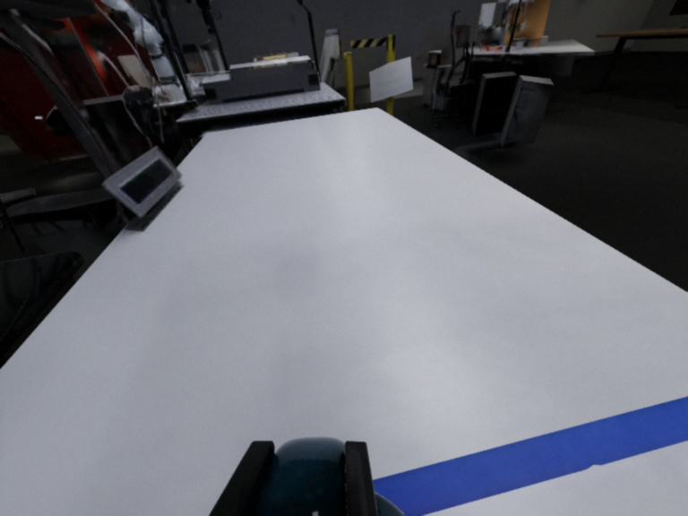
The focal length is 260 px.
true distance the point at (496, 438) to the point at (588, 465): 57 millimetres
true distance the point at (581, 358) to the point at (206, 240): 521 millimetres
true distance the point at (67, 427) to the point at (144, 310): 134 millimetres
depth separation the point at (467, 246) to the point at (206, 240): 79 millimetres
